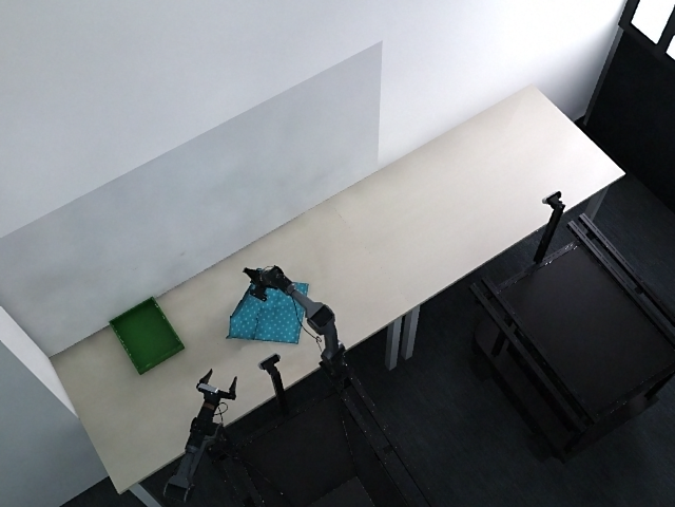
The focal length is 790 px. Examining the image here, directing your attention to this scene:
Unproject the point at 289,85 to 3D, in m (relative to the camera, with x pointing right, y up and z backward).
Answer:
(-0.184, 0.646, -3.036)

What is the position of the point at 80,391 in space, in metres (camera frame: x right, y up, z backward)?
(-1.110, -0.595, -3.417)

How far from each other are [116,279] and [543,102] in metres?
2.343

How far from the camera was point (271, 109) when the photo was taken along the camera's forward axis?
3.084 metres

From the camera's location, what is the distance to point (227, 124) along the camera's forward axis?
2996 millimetres

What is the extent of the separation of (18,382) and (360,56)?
179.0 centimetres

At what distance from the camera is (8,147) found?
2.466 meters

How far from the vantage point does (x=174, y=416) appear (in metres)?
3.353

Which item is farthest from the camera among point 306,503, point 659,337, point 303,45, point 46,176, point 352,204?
point 352,204

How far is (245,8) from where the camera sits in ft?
8.544

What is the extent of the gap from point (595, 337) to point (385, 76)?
1.464 meters

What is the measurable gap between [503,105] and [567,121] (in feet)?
1.112

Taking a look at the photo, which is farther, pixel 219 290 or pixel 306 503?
pixel 219 290

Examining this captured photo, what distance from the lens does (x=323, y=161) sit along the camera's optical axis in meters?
3.581

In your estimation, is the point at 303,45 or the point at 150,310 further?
the point at 150,310

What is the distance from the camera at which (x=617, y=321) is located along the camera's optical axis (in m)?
3.521

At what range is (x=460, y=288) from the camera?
4.454 m
